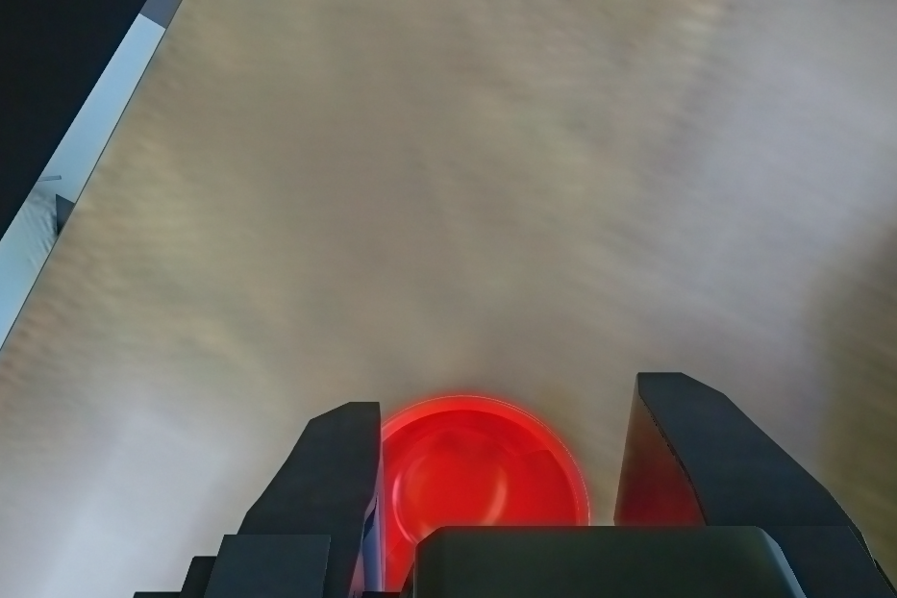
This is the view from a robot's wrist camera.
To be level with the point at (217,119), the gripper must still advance 3 in.
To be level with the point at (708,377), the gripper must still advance 2 in.
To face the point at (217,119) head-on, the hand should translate 2 in to the left and 1 in up.
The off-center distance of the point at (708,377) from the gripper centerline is 2 in to the right.
